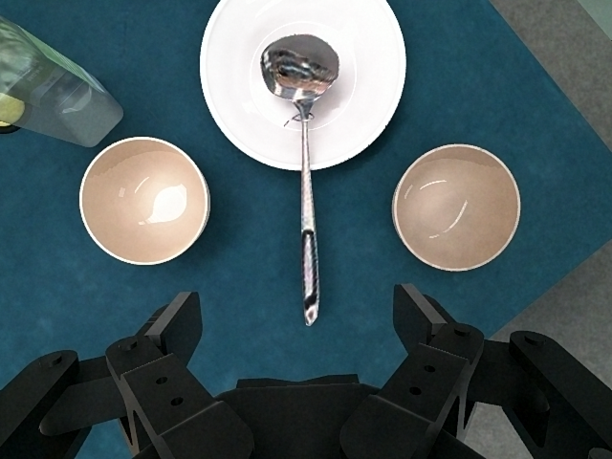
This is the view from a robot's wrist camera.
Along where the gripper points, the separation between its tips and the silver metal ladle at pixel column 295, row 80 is 23.6 cm.
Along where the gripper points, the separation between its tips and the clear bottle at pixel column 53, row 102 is 15.3 cm.
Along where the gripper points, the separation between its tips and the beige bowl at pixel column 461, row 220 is 20.5 cm.
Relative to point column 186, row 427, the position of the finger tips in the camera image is higher.
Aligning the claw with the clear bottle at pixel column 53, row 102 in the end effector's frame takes 20.0 cm left and 10.7 cm up.
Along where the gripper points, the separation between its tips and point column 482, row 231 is 18.3 cm.
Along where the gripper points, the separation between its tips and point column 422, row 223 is 21.0 cm.
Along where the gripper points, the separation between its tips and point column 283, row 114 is 23.2 cm.
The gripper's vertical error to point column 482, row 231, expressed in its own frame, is 1.2 cm down.
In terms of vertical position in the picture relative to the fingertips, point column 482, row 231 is further up.
